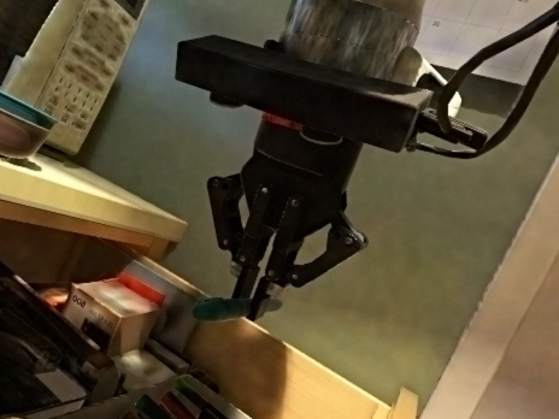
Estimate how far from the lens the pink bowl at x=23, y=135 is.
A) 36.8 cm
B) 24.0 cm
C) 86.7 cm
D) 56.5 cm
A)
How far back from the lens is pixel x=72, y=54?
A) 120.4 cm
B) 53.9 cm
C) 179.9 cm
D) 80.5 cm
B)
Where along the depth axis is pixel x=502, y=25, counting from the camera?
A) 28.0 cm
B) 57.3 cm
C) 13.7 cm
B)
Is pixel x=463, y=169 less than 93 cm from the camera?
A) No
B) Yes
B)
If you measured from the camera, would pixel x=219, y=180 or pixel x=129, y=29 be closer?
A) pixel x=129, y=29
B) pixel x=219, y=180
B)
